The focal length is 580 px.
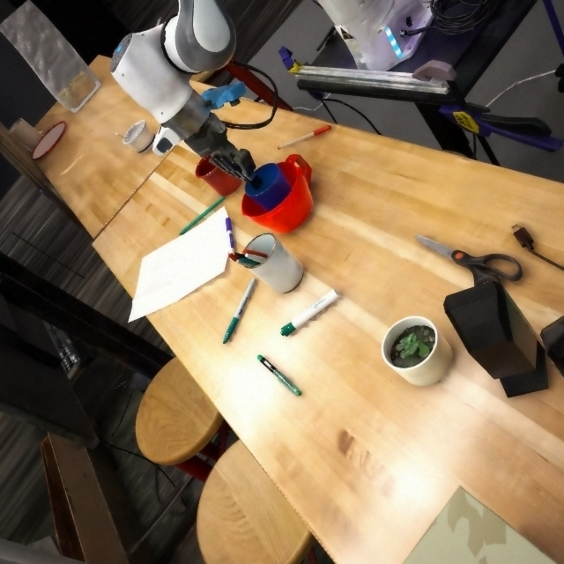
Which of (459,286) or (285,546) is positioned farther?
(285,546)

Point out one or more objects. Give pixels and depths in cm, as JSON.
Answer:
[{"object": "black upright box", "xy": [501, 347], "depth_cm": 60.0}, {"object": "white plant pot", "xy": [414, 347], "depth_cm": 75.7}, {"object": "large bright red cup", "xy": [293, 211], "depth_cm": 108.9}, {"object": "white paper", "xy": [211, 248], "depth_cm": 128.1}]

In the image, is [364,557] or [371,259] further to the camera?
[371,259]

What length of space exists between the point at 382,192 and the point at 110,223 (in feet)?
3.099

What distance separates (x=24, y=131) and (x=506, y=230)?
7.798 feet

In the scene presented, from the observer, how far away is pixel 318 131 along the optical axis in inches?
49.85

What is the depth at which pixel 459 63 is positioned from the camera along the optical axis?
1.201 metres

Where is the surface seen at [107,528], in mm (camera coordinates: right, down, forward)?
(-663, 934, 2181)

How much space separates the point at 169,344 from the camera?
118.2 cm

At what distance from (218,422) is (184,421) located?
109mm

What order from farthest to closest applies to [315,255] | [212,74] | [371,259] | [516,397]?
[212,74] → [315,255] → [371,259] → [516,397]

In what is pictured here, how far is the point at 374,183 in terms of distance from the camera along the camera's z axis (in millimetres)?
1069

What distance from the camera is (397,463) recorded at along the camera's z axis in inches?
29.08

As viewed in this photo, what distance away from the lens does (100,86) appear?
8.405 feet

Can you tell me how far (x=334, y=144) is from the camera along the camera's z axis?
121.8 cm

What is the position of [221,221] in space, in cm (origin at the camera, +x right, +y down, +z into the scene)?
(-13.8, -13.8, 131.4)

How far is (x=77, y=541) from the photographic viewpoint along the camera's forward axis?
233.2cm

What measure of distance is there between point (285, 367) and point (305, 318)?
87 mm
